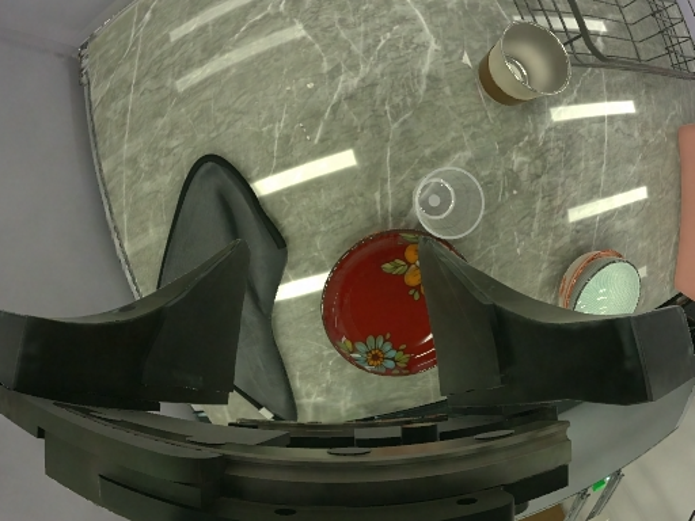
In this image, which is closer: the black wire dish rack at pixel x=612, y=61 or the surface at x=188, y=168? The black wire dish rack at pixel x=612, y=61.
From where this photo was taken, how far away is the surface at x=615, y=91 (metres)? 0.25 metres.
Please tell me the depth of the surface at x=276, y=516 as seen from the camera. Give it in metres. 0.02 metres.
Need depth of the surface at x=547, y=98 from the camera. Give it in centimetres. 27 centimetres.
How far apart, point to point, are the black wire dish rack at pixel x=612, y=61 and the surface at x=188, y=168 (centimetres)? 47 centimetres.
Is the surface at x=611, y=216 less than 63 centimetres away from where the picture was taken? Yes.
